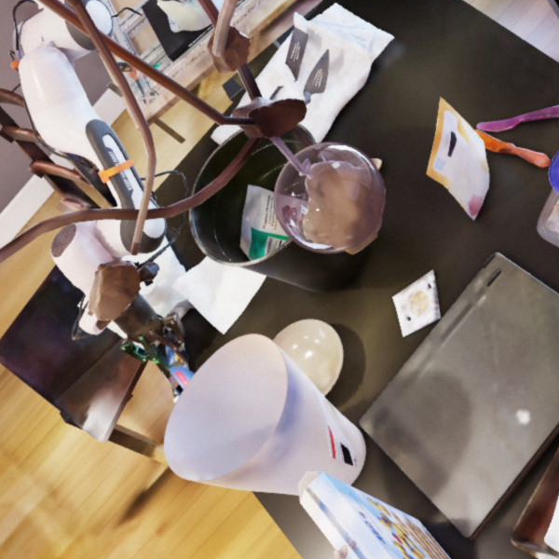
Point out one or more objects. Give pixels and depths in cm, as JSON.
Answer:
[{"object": "closed laptop", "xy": [503, 374], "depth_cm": 190.6}, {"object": "food box", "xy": [348, 517], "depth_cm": 164.4}, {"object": "white translucent bin", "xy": [227, 403], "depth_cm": 195.3}, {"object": "white snack pouch", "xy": [456, 145], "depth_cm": 198.6}]

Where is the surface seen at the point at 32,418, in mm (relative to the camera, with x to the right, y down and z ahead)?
(-761, 429, 3574)

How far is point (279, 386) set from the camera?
1.980 metres

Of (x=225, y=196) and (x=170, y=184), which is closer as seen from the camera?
(x=225, y=196)

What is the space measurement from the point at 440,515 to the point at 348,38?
39.77 inches

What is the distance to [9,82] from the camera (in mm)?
3611

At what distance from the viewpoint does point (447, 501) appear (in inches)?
73.80

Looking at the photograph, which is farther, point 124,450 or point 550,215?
point 124,450

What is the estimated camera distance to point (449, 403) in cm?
193.9

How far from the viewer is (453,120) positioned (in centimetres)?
199.5

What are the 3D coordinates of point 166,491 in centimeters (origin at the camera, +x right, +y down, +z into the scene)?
(-31.1, 58.3, 318.9)

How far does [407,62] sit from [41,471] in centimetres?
181.6

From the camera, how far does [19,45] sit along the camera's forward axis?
7.252 feet

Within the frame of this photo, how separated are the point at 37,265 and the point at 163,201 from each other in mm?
1419

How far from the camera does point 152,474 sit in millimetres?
3237

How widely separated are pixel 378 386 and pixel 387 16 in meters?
0.798

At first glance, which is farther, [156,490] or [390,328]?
[156,490]

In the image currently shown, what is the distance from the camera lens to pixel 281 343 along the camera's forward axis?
2162mm
